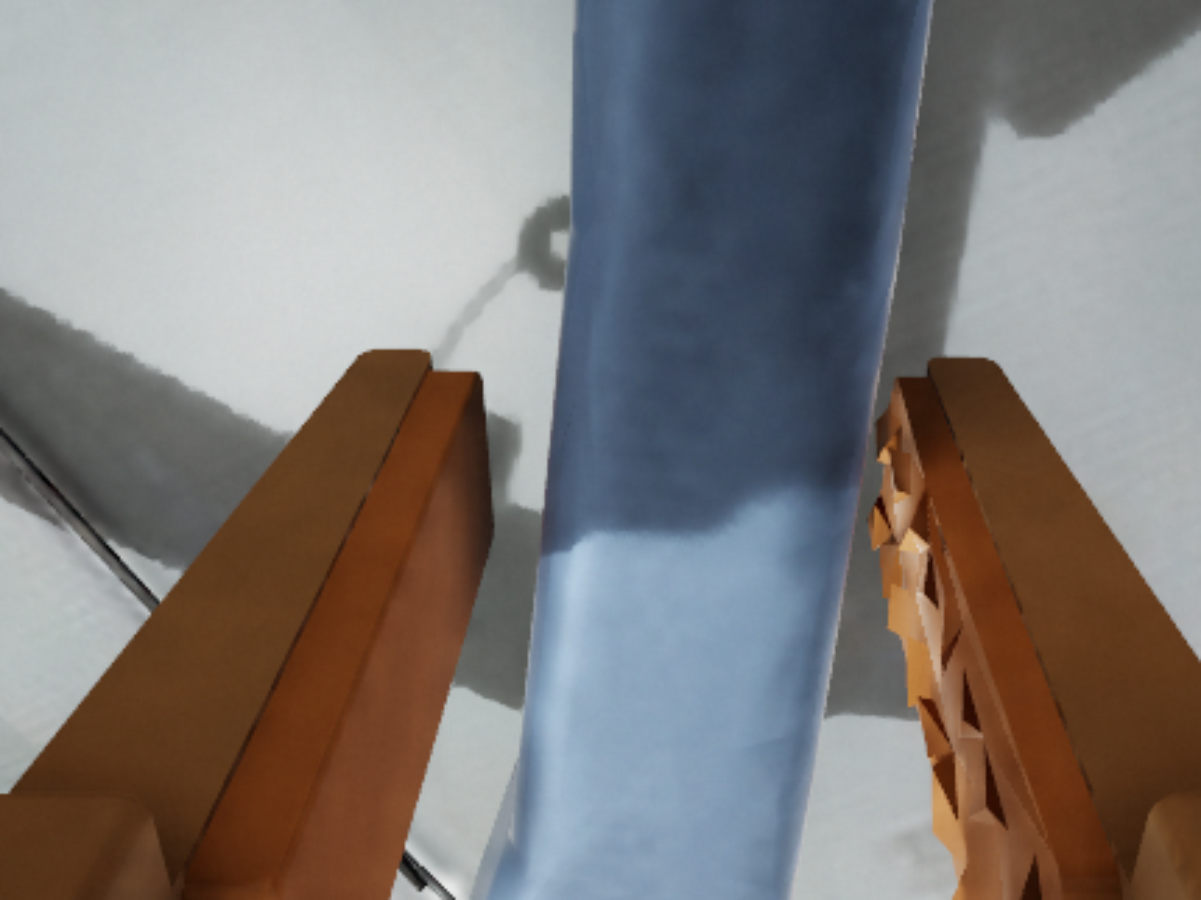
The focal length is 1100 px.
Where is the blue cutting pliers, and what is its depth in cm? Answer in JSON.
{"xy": [758, 398], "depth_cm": 5.5}
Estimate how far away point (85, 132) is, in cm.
10.0
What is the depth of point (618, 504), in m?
0.058
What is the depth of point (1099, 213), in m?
0.105
